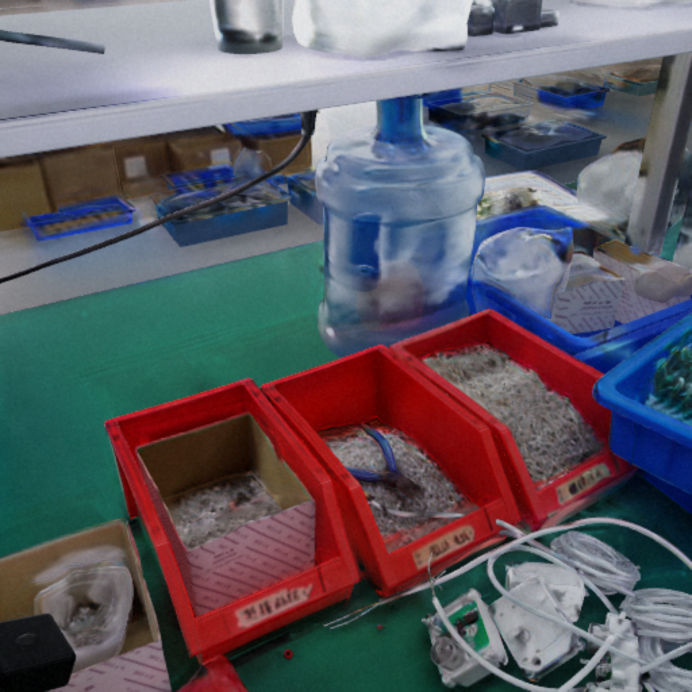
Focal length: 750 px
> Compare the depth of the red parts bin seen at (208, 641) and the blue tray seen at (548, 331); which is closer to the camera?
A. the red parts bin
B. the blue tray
A
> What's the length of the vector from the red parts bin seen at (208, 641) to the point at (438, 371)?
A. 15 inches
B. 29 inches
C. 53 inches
A
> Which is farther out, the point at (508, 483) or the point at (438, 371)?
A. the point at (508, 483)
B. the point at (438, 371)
B
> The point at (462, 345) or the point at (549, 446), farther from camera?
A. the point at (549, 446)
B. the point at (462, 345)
B
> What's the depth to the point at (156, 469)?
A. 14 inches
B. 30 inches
B
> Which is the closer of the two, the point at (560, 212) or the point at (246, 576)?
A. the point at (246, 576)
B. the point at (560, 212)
A
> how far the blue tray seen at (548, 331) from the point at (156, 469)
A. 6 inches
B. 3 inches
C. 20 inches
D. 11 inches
C
